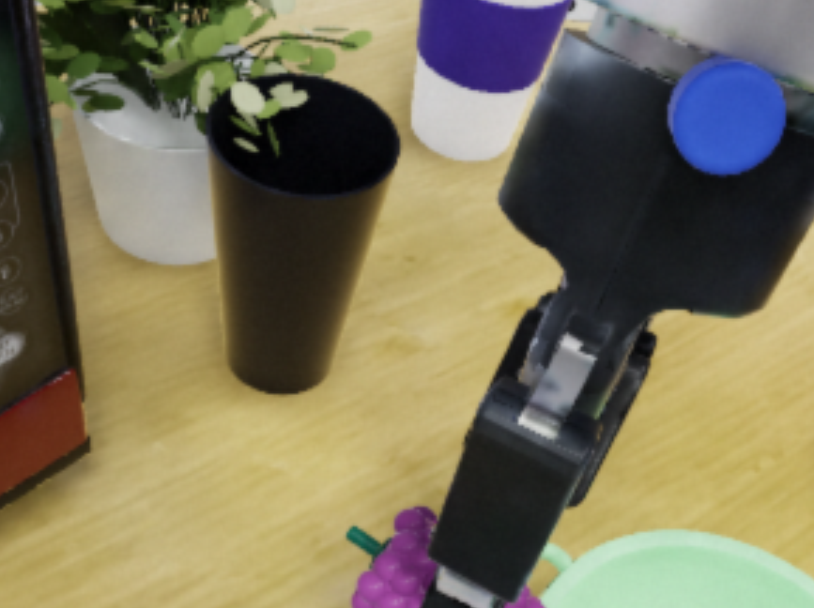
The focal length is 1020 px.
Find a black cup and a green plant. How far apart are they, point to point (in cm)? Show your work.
Black cup: pixel (291, 311), depth ≈ 43.9 cm
Green plant: pixel (136, 68), depth ≈ 46.9 cm
Difference across the image ≈ 13.6 cm
Depth difference = 46.9 - 43.9 = 3.0 cm
Distance = √(difference across the image² + depth difference²) = √(13.6² + 3.0²) = 13.9 cm
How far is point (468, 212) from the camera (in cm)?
60.0
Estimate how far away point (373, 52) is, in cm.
67.8
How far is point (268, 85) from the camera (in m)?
0.424
